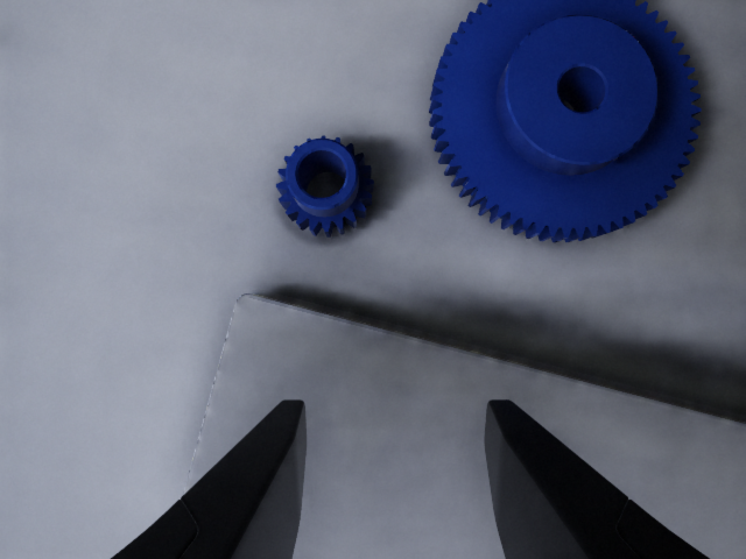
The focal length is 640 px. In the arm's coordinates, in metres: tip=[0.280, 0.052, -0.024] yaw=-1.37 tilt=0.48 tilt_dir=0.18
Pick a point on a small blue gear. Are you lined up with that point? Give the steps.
Small blue gear: pixel (323, 209)
Where the gripper would land: (390, 408)
Error right in the image: about -0.015 m
Error up in the image: about 0.043 m
Image right, in the arm's axes = (cos(yaw), sin(yaw)) = (cos(-1.37), sin(-1.37)) = (0.199, -0.980)
Image up, in the arm's axes = (-sin(yaw), cos(yaw)) = (0.980, 0.199)
Move = error right * image right + error up * image up = -0.015 * (0.199, -0.980) + 0.043 * (0.980, 0.199) = (0.039, 0.023) m
Target = tip + move = (0.280, 0.052) + (0.039, 0.023) = (0.319, 0.075) m
Length of the move = sqrt(0.039^2 + 0.023^2) = 0.045 m
Lined up (within 0.02 m)? 0.045 >= 0.02, so no
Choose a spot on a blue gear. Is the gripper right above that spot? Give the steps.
Blue gear: pixel (504, 57)
Where the gripper would land: (390, 408)
Error right in the image: about 0.027 m
Error up in the image: about 0.080 m
Image right, in the arm's axes = (cos(yaw), sin(yaw)) = (cos(-1.37), sin(-1.37)) = (0.199, -0.980)
Image up, in the arm's axes = (-sin(yaw), cos(yaw)) = (0.980, 0.199)
Move = error right * image right + error up * image up = 0.027 * (0.199, -0.980) + 0.080 * (0.980, 0.199) = (0.084, -0.011) m
Target = tip + move = (0.280, 0.052) + (0.084, -0.011) = (0.364, 0.041) m
Length of the move = sqrt(0.084^2 + (-0.011)^2) = 0.085 m
Lined up (within 0.02 m)? 0.085 >= 0.02, so no
